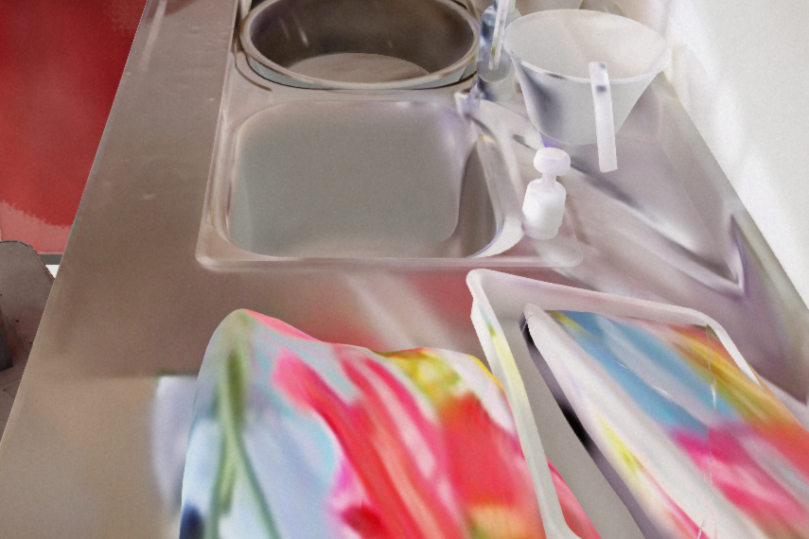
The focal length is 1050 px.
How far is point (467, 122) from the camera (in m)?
1.171
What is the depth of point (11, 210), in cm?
194.8
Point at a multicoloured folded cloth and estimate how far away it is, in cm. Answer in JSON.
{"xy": [680, 468], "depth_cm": 63.5}
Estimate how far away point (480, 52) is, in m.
1.132
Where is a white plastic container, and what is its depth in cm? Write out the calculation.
Position in the image: (574, 82)
Endpoints: (502, 38), (634, 104)
Apparent span = √((634 − 502)² + (104 − 38)²) = 148 px
Physical span ≈ 14.8 cm
Depth = focal length × physical span ÷ apparent span = 1050 × 14.8 ÷ 148 = 105.0 cm
